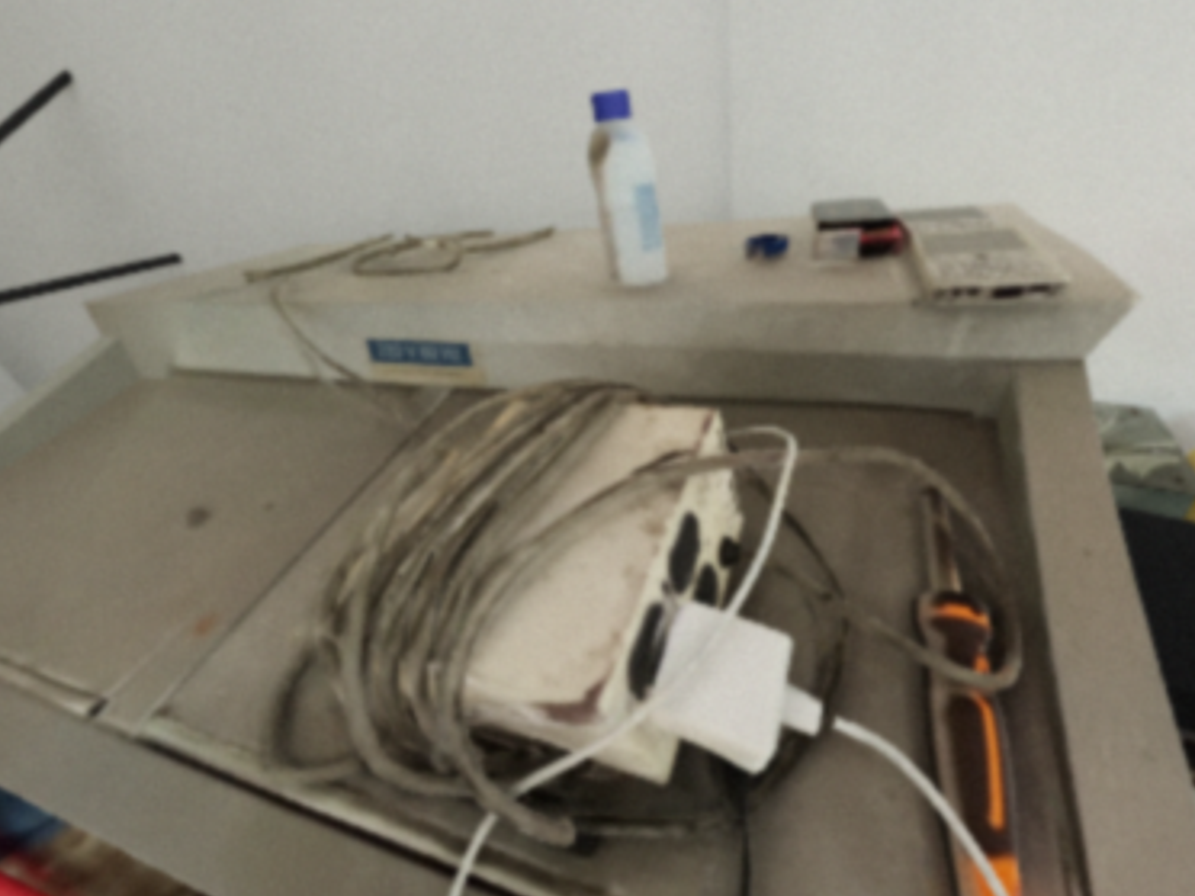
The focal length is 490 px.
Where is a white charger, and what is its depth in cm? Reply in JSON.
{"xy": [695, 692], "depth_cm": 16.4}
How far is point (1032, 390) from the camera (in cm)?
29.8
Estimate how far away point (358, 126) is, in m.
0.802
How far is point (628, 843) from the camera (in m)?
0.214
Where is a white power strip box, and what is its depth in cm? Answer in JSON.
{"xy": [579, 602], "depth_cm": 17.9}
